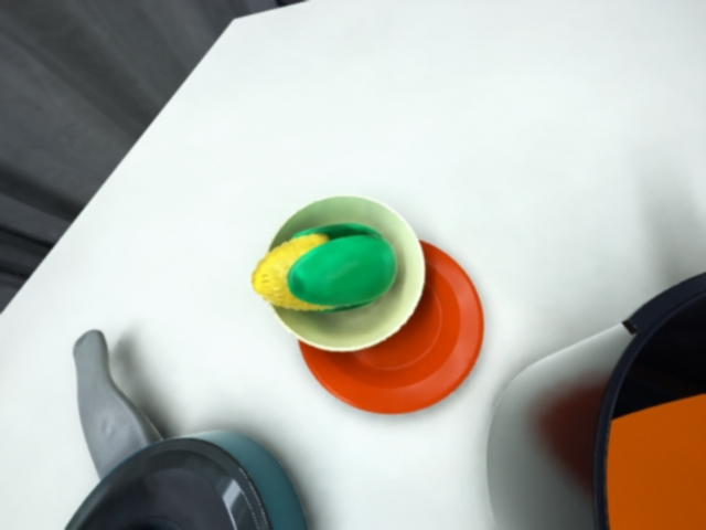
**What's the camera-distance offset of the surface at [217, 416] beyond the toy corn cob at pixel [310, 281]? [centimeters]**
3.9

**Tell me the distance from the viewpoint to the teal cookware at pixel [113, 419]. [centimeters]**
12.7

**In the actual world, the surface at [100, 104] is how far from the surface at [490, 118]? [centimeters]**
85.8

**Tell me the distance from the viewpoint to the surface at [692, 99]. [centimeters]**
15.8

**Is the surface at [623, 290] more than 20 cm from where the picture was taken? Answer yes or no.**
No

